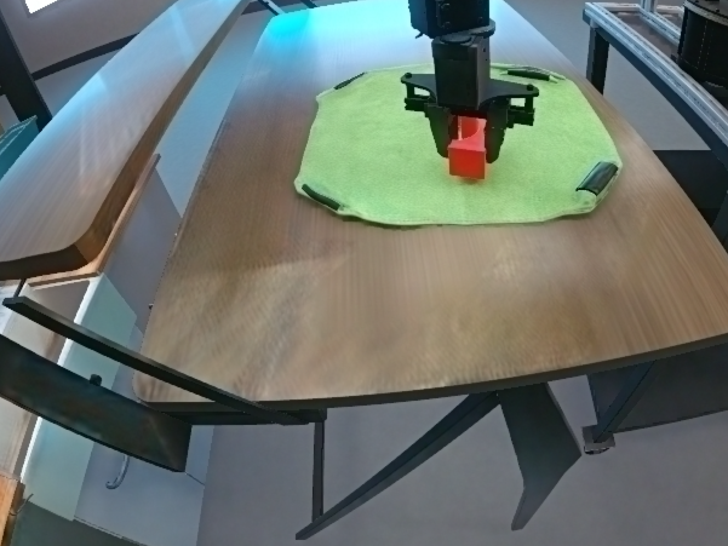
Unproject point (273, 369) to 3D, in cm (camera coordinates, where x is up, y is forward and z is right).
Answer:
(-5.8, 26.9, -5.4)

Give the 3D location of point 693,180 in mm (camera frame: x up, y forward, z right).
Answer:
(159, 666, 591)

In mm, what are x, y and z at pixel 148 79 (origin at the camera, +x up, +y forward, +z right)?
(147, 302, -164)

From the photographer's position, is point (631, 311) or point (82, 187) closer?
point (82, 187)

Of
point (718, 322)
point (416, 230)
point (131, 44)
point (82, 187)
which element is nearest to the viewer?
point (82, 187)

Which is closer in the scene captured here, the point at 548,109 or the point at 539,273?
the point at 539,273

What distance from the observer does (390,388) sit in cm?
25.0

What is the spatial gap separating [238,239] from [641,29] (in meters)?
0.65

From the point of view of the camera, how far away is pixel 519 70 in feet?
1.52

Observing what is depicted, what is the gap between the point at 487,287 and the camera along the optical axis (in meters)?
0.29

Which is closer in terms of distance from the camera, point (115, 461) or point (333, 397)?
point (333, 397)

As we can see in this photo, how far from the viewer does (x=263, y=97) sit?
525 millimetres

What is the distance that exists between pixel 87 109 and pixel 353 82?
0.31 meters

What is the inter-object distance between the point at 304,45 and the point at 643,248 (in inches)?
22.05

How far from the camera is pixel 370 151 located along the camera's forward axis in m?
0.40

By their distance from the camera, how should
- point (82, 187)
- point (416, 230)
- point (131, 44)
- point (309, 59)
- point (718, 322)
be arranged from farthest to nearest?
point (309, 59) → point (131, 44) → point (416, 230) → point (718, 322) → point (82, 187)

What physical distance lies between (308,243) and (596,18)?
1.835 feet

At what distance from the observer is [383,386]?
0.825ft

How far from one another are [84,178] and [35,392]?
0.408 feet

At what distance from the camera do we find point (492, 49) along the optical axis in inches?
21.24

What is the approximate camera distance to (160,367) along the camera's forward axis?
0.720 feet

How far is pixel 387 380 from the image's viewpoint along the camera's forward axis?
25.4cm

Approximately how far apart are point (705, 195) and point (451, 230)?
2.047 ft
